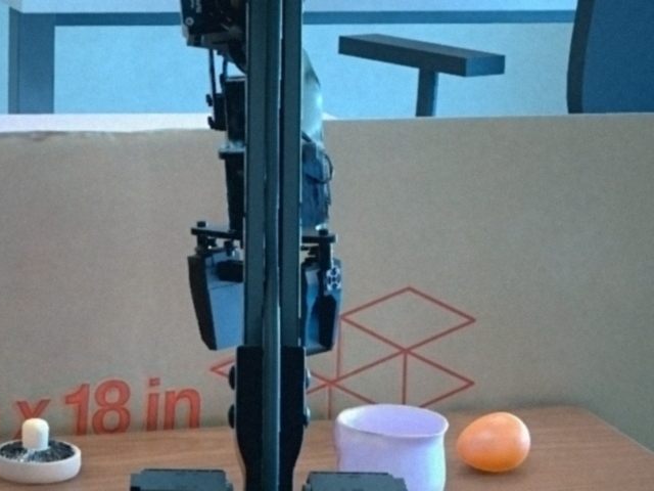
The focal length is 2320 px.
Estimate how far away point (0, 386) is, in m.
1.279
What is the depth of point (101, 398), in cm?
129.9
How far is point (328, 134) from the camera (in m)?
1.309
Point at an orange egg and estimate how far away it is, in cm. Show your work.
Pixel: (478, 443)
Edges: (457, 441), (530, 441)
Apparent size = 530 - 457 = 73 px
Real size: about 3.9 cm
Depth = focal length * real size / apparent size = 2320 * 3.9 / 73 = 123.9 cm
